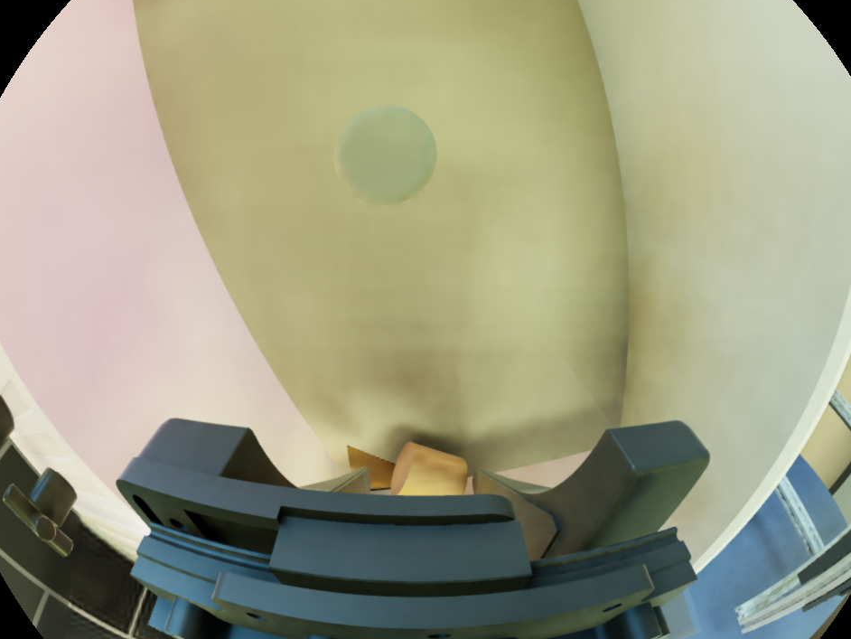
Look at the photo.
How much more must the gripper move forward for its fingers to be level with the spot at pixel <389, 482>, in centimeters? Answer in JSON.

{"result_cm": 2.3}

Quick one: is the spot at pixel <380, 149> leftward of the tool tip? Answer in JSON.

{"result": true}

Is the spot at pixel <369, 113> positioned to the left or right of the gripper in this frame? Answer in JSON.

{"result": "left"}

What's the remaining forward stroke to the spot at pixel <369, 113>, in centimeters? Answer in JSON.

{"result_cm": 0.9}

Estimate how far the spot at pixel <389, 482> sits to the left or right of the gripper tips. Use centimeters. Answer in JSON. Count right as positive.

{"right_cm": -2.0}

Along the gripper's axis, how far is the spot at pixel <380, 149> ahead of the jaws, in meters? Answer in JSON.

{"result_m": 0.010}

